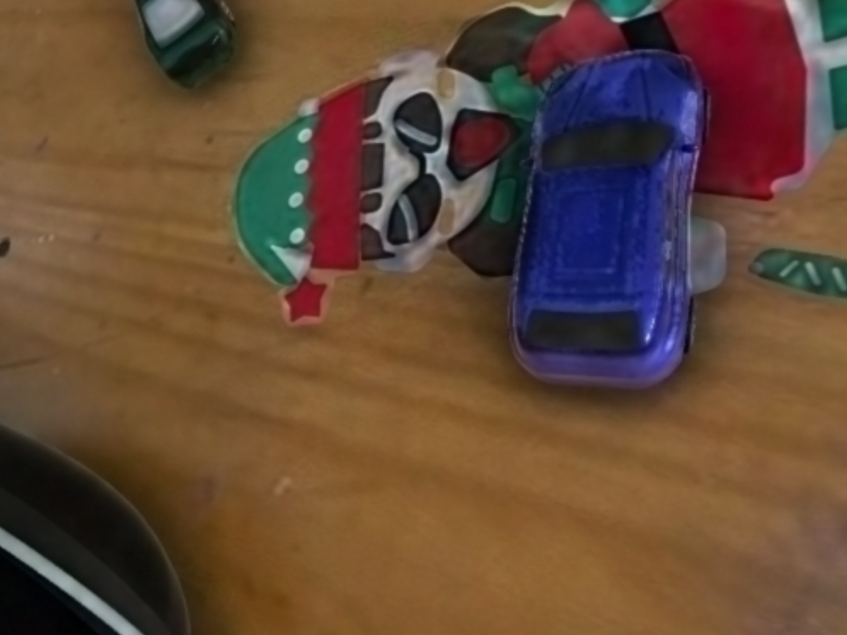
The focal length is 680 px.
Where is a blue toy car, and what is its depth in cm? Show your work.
Position in the image: (621, 118)
Opposite edges: (596, 386), (620, 52)
Size in pixels = √((620 - 596)² + (386 - 52)²) = 335 px
True size ≈ 6.8 cm
Distance = focal length · true size / size in pixels = 680 · 6.8 / 335 = 13.8 cm
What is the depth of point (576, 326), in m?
0.119
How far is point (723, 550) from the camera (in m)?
0.119
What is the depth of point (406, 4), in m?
0.188
